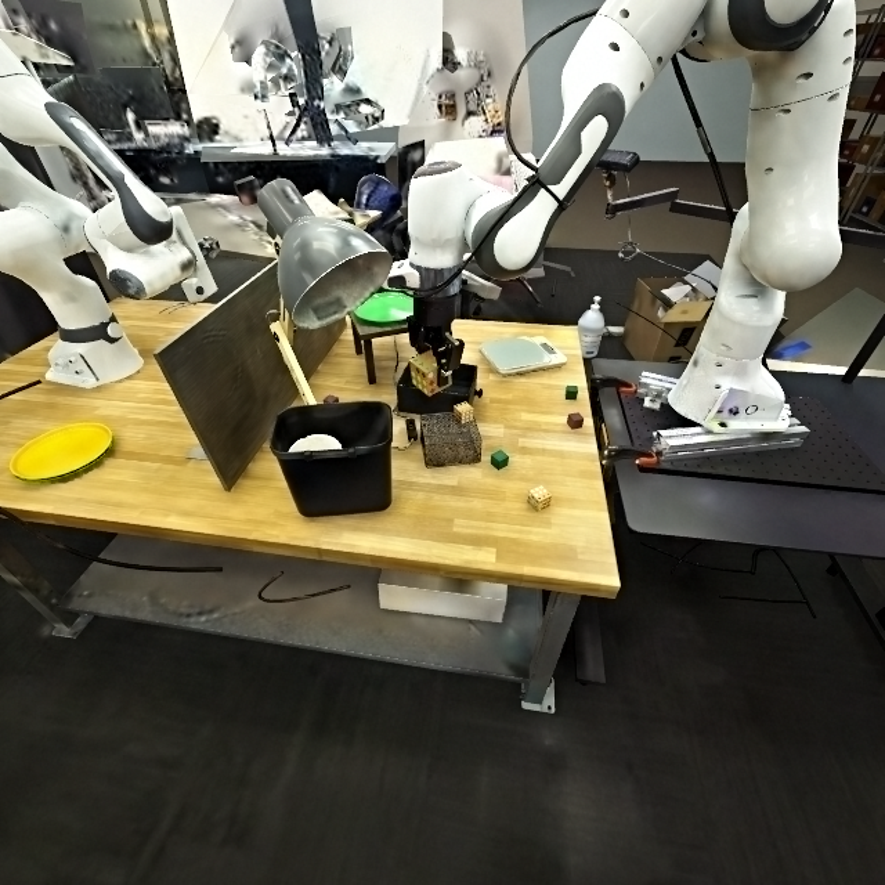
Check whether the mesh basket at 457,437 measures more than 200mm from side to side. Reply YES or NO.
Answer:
NO
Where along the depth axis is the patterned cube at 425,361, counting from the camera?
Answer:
837mm
